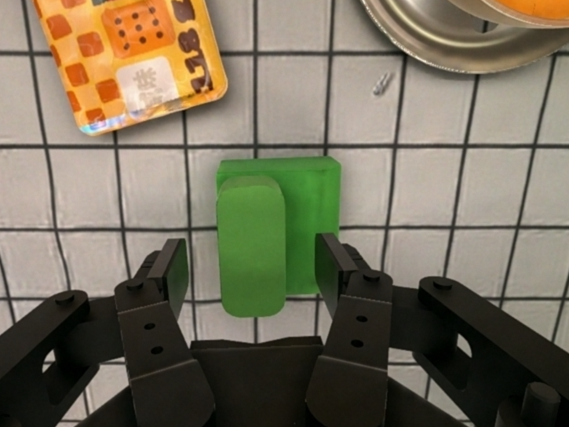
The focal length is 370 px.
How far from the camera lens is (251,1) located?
181 millimetres

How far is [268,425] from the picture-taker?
0.214 ft

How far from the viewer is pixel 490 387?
8.9cm

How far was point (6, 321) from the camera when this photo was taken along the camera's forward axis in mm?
219

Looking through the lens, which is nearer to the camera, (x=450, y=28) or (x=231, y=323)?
(x=450, y=28)

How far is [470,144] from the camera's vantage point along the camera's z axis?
0.21 metres

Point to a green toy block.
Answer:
[269, 252]

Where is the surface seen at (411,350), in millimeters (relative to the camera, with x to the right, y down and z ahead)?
(36, 39, 113)

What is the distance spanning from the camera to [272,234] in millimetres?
158

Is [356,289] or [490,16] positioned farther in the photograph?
[490,16]

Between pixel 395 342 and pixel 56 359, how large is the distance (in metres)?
0.10

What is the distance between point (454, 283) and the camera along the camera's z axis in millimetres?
112

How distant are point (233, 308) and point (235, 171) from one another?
0.06 meters

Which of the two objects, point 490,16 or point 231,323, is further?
point 231,323

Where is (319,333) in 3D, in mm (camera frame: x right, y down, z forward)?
(21, 77, 244)

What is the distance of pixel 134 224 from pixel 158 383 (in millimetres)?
158

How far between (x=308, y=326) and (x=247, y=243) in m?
0.11

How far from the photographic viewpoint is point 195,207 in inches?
8.22
